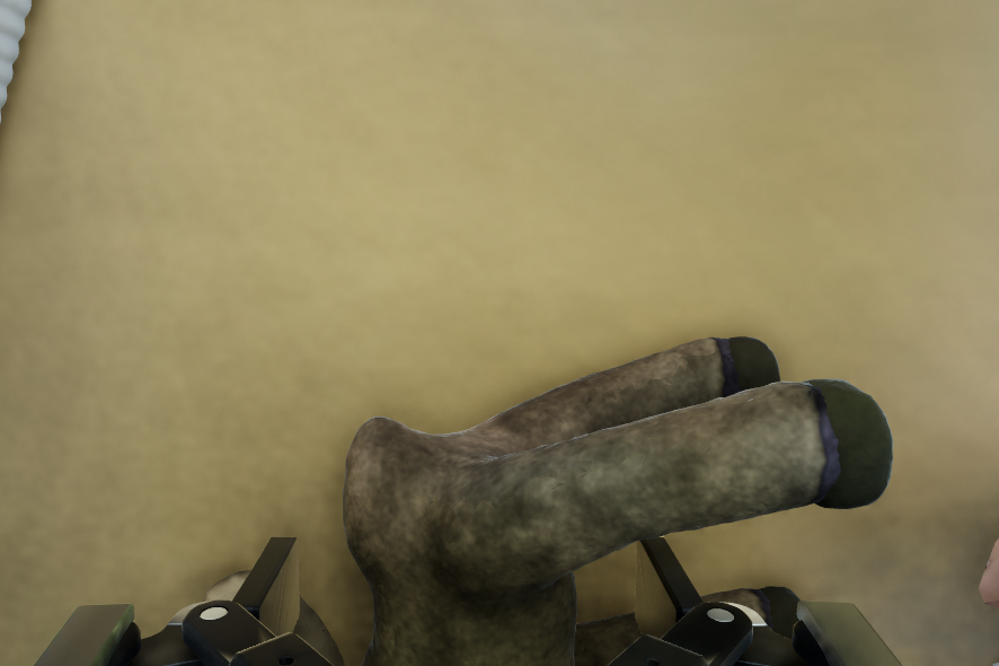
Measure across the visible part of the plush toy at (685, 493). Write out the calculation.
Physical size ≈ 11.6 cm
Opposite edges: (361, 571), (892, 444)
Size in pixels = sqrt((892 - 361)^2 + (571 - 444)^2) = 546 px
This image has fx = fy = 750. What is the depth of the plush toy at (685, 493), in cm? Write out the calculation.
Depth = focal length * physical size / size in pixels = 750 * 11.6 / 546 = 15.9 cm
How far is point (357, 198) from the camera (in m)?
0.206
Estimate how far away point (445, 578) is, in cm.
16.5
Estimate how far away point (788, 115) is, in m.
0.202
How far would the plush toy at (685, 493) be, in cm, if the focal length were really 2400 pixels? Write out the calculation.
Depth = focal length * physical size / size in pixels = 2400 * 11.6 / 546 = 51.0 cm
